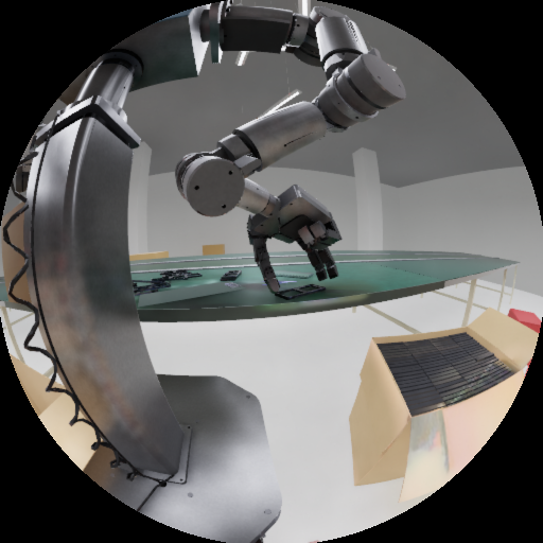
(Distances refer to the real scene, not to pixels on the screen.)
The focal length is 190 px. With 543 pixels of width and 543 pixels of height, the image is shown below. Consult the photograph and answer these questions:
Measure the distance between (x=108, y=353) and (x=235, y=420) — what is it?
395mm

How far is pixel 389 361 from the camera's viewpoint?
1.657ft

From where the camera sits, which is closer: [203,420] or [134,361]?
[134,361]

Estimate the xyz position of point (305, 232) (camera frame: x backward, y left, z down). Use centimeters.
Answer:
(-36.8, -6.9, -7.7)

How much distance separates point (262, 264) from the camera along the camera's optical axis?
393 millimetres

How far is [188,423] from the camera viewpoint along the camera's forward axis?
14.19 inches

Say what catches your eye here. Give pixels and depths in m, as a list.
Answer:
- open cardboard box (449, 379): 0.326 m

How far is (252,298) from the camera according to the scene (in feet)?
1.362

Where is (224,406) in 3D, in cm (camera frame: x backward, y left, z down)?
(-44.4, 13.8, 39.5)

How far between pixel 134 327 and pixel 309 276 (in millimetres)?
514

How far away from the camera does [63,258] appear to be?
11.2cm

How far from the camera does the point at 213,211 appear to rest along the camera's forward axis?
0.175 m

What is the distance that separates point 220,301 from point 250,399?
13.29 inches

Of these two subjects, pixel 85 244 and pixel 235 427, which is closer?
pixel 85 244

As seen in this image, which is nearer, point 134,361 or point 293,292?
point 134,361

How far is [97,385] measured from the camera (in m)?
0.137

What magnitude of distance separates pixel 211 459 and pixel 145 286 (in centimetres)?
50.3

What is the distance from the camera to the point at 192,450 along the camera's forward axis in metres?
0.278
